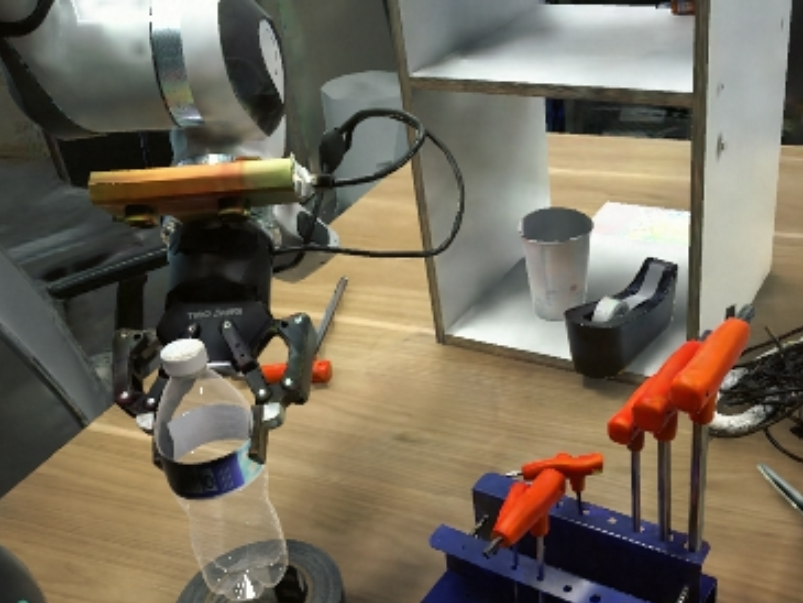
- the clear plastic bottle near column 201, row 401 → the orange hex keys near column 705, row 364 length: 31.8 cm
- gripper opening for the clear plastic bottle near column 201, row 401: 6.3 cm
